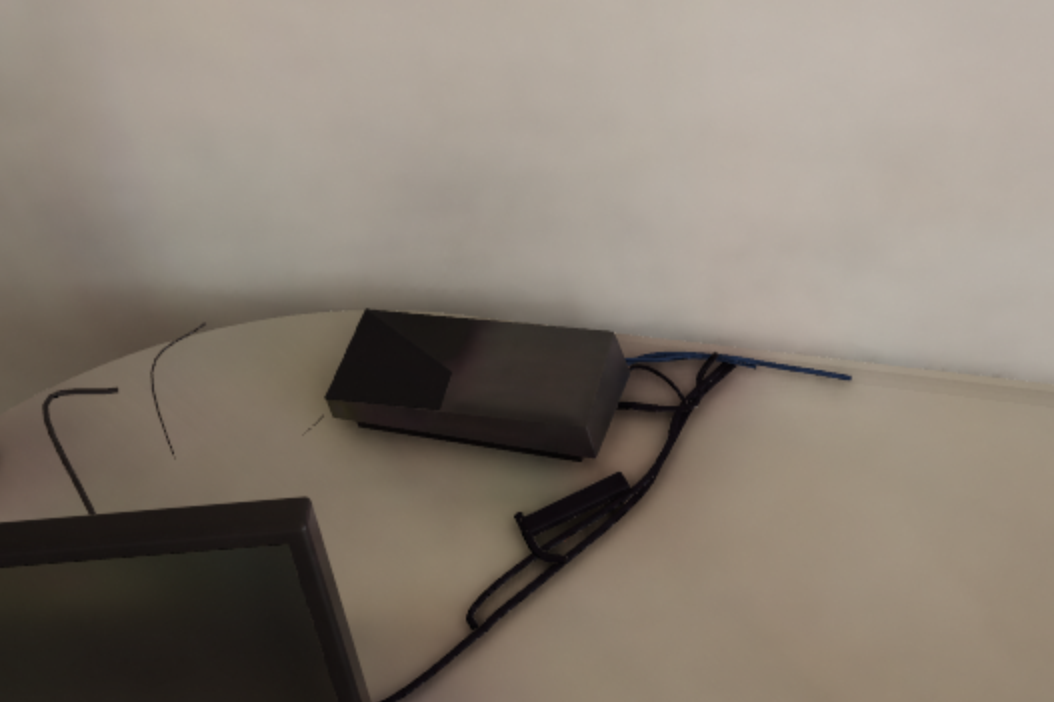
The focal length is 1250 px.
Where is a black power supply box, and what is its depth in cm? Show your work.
Position in the image: (543, 371)
Edge pixels: (344, 358), (619, 400)
Span in pixels = sqrt((619 - 344)**2 + (400 - 358)**2) = 278 px
Actual span ~ 27.1 cm
Depth = focal length * actual span / span in pixels = 1250 * 27.1 / 278 = 121.9 cm
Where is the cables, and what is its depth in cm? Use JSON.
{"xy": [551, 513], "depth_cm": 111.0}
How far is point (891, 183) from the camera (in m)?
1.03
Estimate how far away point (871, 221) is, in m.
1.07
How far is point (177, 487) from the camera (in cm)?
119.0
